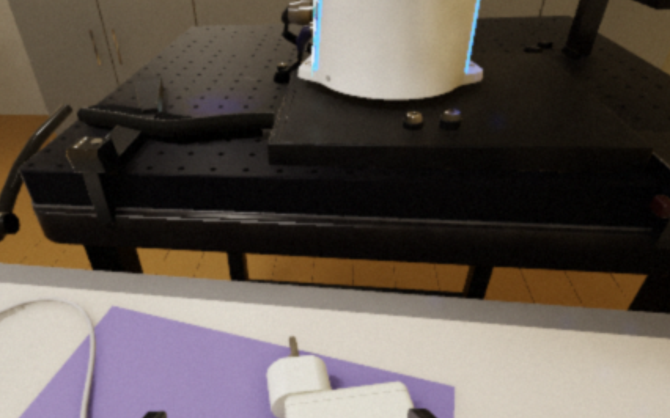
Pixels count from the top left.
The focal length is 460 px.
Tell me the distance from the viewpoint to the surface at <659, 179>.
390 millimetres
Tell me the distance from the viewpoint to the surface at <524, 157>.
396 millimetres
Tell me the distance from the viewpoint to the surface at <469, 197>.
395 millimetres
